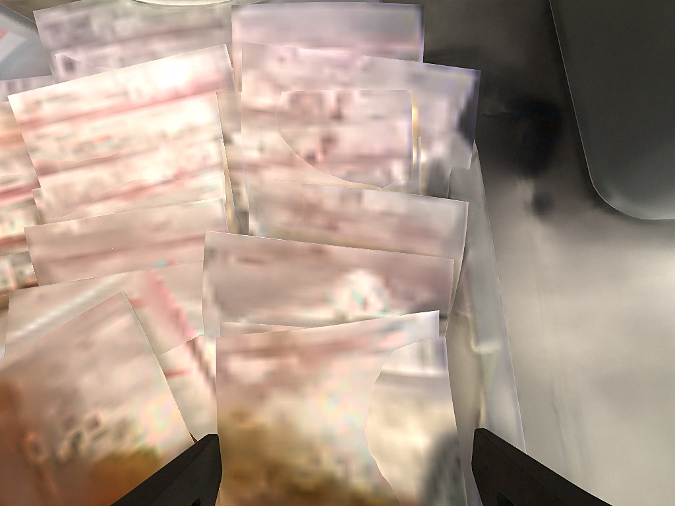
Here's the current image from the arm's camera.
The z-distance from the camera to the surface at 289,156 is 124 mm.
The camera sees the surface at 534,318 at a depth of 179 mm.
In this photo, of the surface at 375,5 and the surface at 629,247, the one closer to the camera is the surface at 375,5.
